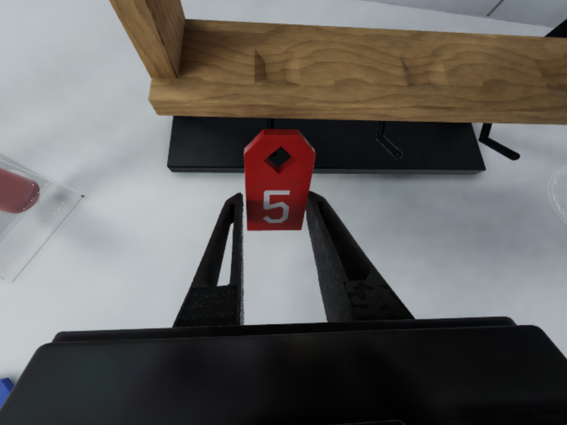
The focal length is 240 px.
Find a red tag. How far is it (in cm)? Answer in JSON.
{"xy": [267, 203], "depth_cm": 11.6}
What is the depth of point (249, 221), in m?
0.12
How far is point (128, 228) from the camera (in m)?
0.20
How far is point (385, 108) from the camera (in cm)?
9.3
